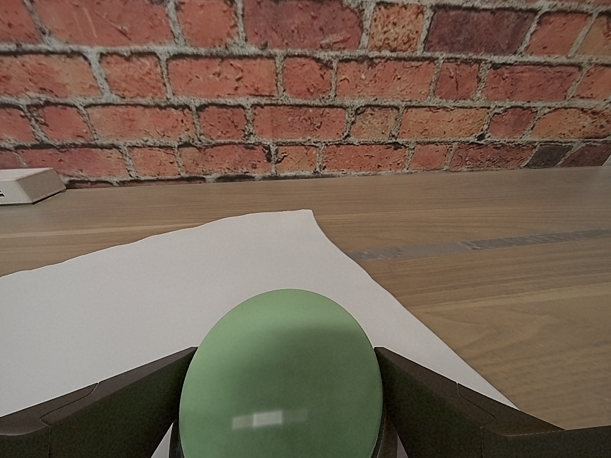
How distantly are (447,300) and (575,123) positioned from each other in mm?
600

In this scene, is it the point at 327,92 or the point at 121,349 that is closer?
the point at 121,349

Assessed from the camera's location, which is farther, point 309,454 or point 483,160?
point 483,160

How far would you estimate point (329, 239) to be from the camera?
26.6cm

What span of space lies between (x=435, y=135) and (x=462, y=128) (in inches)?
2.30

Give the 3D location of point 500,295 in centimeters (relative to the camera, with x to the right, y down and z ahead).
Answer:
(18.5, 6.3, 19.7)

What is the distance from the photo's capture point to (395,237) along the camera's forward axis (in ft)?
0.908

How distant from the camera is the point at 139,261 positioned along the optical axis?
0.771ft

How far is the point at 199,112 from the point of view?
38.0 cm

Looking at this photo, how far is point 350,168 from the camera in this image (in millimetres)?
466

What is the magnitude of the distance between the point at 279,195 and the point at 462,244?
29.0 centimetres

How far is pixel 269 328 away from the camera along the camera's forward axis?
7.7 centimetres

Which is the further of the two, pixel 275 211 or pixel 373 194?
pixel 373 194

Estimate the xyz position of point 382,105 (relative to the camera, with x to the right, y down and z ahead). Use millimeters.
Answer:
(149, -238, 400)

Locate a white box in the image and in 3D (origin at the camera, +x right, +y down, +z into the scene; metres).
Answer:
[13, 185], at (-0.485, -0.073, 0.344)

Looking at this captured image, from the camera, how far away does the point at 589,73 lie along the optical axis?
40.1 centimetres

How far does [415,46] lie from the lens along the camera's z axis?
35.7cm
